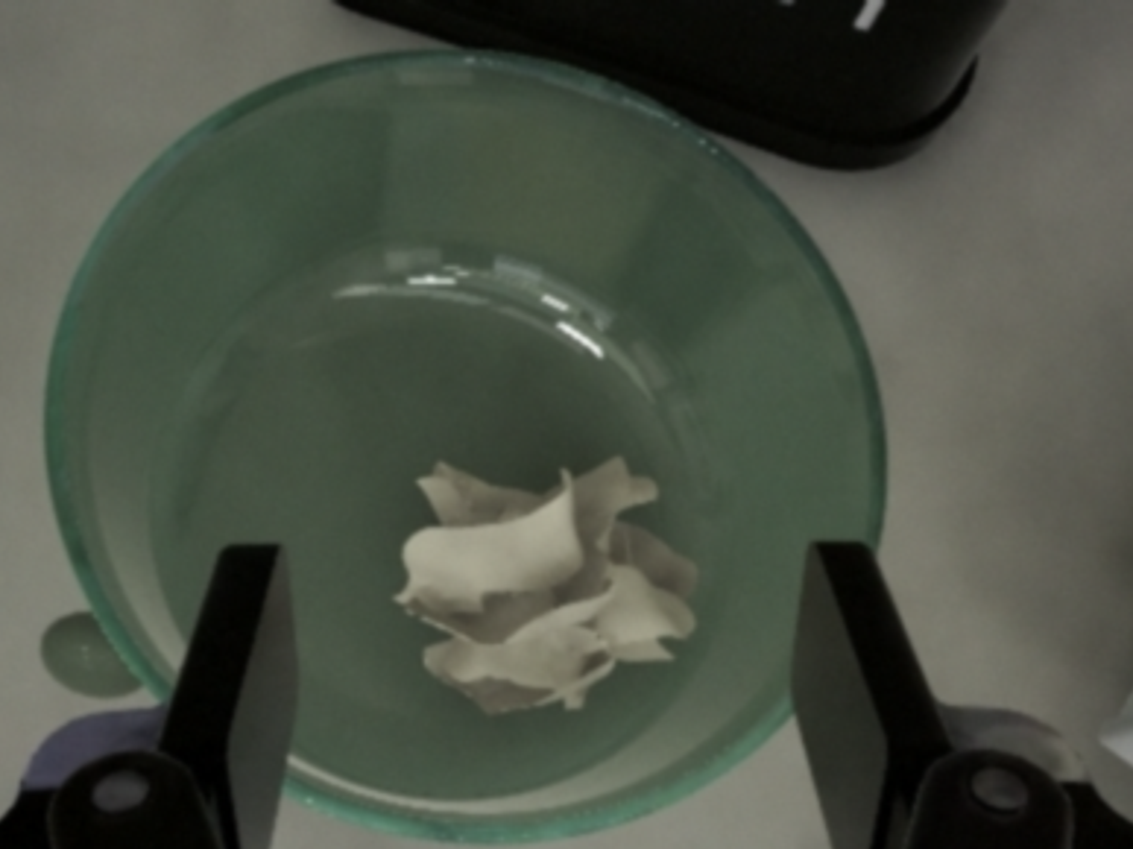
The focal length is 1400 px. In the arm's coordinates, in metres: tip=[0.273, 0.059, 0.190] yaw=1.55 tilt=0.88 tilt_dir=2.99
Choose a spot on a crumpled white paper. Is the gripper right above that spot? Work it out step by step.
Crumpled white paper: pixel (522, 554)
Spot straight below the gripper: (427, 765)
Gap right in the image: about 0.011 m
Gap up in the image: about 0.029 m
Image right, in the arm's axes = (cos(yaw), sin(yaw)) = (cos(1.55), sin(1.55)) = (0.021, 1.000)
Image up, in the arm's axes = (-sin(yaw), cos(yaw)) = (-1.000, 0.021)
Move = gap right * image right + gap up * image up = 0.011 * (0.021, 1.000) + 0.029 * (-1.000, 0.021) = (-0.029, 0.012) m
New position = tip + move = (0.273, 0.059) + (-0.029, 0.012) = (0.244, 0.071) m
Length of the move = sqrt((-0.029)^2 + 0.012^2) = 0.031 m
Lined up (within 0.02 m)? 0.031 >= 0.02, so no
